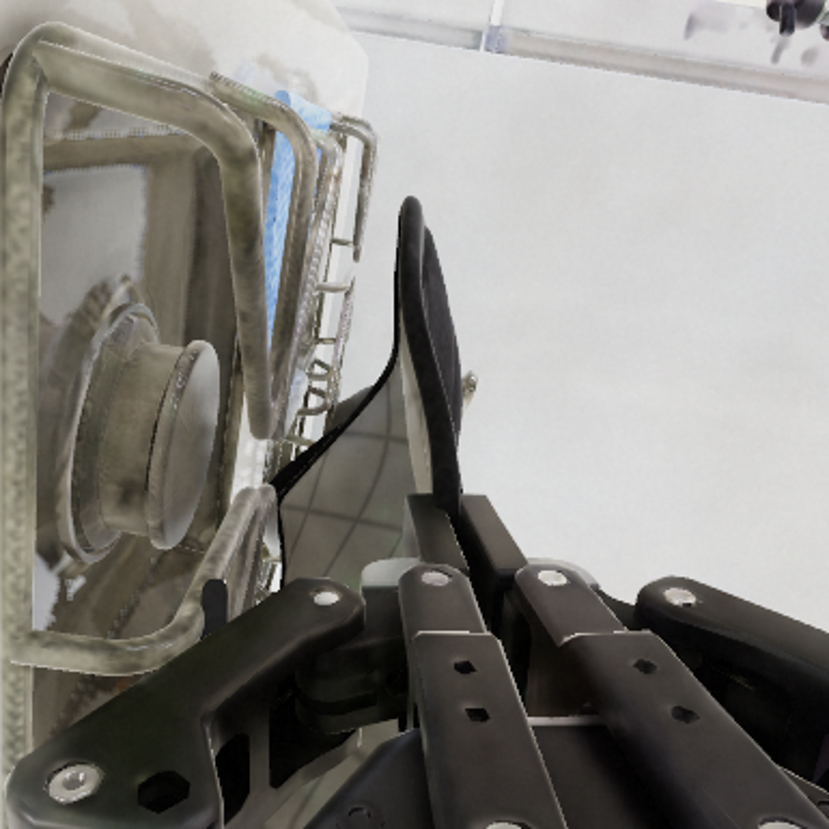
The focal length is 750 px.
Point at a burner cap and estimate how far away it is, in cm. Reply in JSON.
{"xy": [184, 459], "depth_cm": 22.1}
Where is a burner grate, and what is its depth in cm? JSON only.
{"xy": [57, 65], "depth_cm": 10.9}
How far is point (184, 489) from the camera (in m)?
0.228
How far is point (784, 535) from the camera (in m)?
0.877
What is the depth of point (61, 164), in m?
0.174
